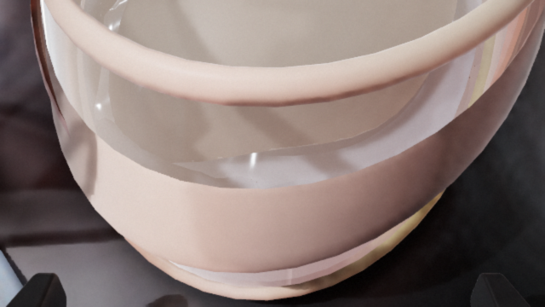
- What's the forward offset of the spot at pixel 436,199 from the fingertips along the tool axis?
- 2.7 centimetres
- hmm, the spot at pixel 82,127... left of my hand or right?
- left
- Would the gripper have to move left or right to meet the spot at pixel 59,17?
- left
